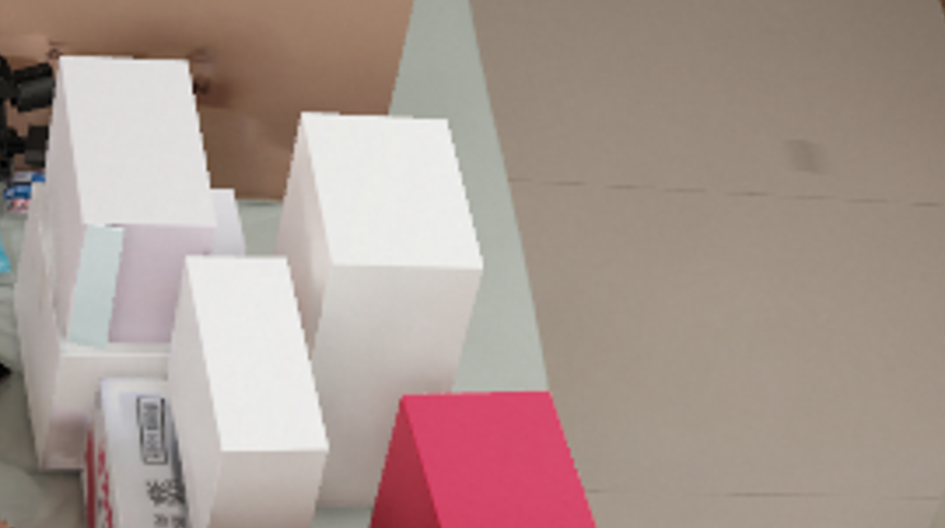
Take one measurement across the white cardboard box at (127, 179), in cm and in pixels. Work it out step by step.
Actual size ≈ 38.9 cm
Opposite edges: (112, 60), (148, 341)
Apparent size = √((148 - 112)² + (341 - 60)²) = 283 px
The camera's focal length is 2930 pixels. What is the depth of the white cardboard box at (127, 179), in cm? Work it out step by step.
Distance = focal length · actual size / apparent size = 2930 · 38.9 / 283 = 402.7 cm
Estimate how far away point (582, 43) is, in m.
5.88
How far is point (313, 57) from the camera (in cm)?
433.2
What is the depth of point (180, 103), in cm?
393.3
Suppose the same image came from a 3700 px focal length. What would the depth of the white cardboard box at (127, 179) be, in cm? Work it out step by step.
Distance = focal length · actual size / apparent size = 3700 · 38.9 / 283 = 508.6 cm
